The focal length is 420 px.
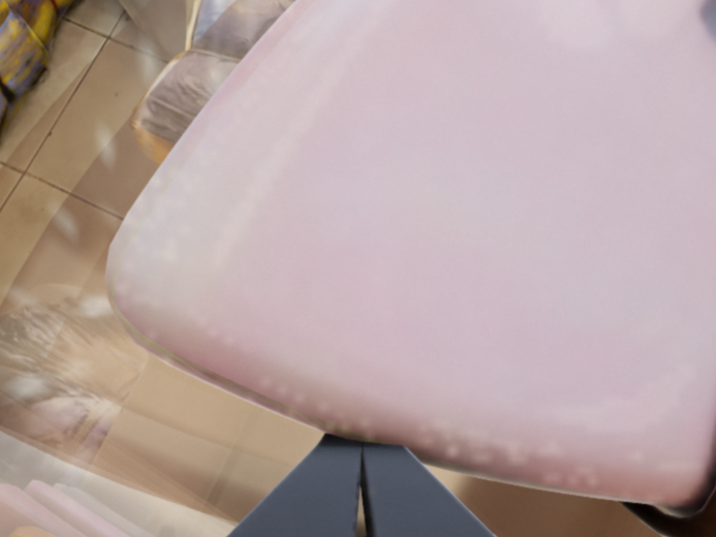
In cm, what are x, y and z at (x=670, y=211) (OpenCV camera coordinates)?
(6.9, -1.3, 9.5)

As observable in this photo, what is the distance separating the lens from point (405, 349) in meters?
0.076

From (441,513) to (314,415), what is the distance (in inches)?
1.08

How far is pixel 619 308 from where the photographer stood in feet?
0.284

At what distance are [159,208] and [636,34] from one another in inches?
4.70

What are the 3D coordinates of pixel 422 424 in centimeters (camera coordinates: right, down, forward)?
(1.1, 2.8, 7.4)

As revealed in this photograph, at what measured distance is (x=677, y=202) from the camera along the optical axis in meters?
0.096

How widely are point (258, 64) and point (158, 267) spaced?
0.049 meters

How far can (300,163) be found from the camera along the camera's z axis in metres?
0.082

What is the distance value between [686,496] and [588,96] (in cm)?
8.7

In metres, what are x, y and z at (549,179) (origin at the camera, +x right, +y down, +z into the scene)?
(0.041, -0.019, 0.092)

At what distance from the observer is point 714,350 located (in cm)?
8.8

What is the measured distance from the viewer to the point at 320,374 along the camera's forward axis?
0.073 m

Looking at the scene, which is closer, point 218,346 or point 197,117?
point 218,346

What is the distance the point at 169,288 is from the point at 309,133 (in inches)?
1.55

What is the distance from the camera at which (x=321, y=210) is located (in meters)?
0.080

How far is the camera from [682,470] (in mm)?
81

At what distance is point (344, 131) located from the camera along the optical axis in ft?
0.281
